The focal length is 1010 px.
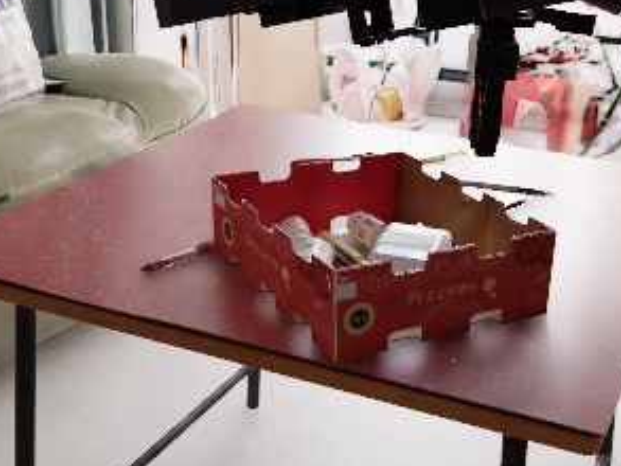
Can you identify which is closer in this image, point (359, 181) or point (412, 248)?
point (412, 248)

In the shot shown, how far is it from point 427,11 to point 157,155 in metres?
0.904

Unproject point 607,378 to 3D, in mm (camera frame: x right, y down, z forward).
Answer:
(271, 133, 921)

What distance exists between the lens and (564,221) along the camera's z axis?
130.5 cm

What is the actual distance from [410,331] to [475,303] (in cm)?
7.0

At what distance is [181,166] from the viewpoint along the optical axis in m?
1.469

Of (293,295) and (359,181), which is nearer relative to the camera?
(293,295)

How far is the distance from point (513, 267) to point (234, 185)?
13.29 inches

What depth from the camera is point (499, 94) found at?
127.5 cm

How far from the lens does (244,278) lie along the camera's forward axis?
43.24 inches

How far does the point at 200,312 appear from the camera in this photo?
102.1cm

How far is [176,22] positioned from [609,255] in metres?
0.681

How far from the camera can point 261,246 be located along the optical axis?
1.038m

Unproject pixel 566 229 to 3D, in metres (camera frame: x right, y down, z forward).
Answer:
(0.324, -0.004, 1.276)

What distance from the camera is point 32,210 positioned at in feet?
4.222

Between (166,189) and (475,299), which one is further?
(166,189)

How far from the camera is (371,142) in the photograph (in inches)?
63.18
